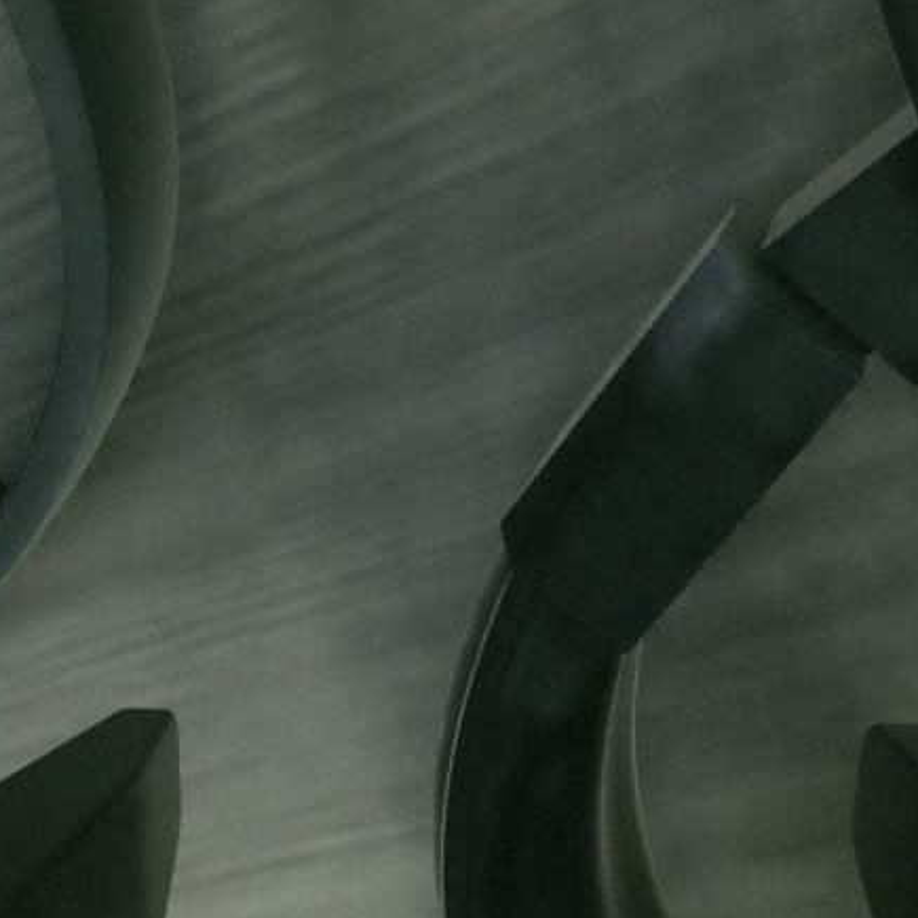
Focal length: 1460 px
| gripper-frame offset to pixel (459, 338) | 0.4 cm left, 2.3 cm up and 4.9 cm forward |
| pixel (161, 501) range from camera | 16.5 cm |
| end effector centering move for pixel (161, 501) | 3.7 cm left and 0.2 cm up |
